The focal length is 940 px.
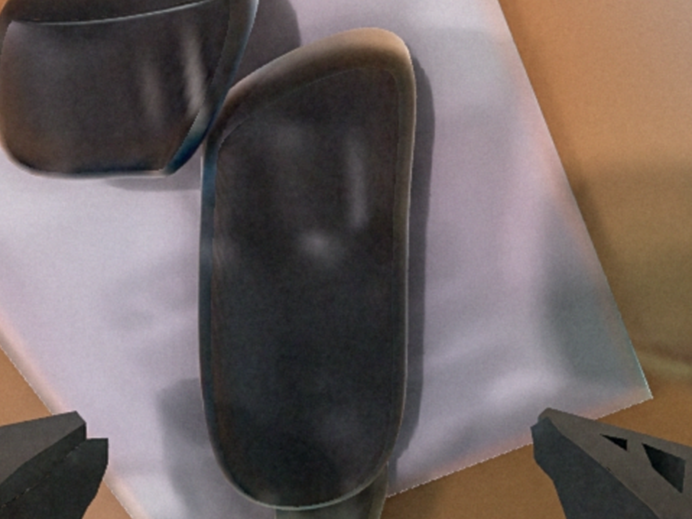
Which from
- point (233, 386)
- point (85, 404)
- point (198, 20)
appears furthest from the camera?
point (85, 404)

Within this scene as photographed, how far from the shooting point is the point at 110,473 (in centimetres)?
17.4

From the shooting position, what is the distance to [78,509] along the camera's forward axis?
0.115 m

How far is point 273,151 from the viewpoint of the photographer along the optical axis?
0.418 ft

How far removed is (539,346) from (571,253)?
1.8 cm

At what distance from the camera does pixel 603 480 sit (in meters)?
0.098

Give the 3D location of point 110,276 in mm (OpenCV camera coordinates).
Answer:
(-38, 3, 154)

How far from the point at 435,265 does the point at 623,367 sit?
0.039m

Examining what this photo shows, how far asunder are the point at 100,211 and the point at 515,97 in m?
0.067

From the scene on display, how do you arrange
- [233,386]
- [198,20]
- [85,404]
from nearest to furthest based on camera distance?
[198,20]
[233,386]
[85,404]

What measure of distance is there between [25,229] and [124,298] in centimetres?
1.9

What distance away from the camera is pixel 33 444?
0.108 m

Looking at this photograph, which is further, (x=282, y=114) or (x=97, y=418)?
(x=97, y=418)

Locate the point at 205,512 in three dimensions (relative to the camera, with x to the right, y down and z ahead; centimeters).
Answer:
(-2.6, 4.6, 17.9)

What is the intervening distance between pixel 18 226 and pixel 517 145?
0.260ft

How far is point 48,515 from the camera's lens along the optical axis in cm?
10.6

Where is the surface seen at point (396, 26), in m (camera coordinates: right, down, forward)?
(0.007, -0.034, 0.134)

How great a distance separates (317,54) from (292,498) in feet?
0.243

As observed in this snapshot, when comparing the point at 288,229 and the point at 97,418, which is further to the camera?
the point at 97,418

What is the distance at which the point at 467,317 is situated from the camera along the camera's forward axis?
0.519 ft

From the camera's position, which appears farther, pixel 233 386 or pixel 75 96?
pixel 233 386

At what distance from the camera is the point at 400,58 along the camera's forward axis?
0.124 metres

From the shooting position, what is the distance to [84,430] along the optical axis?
0.388ft
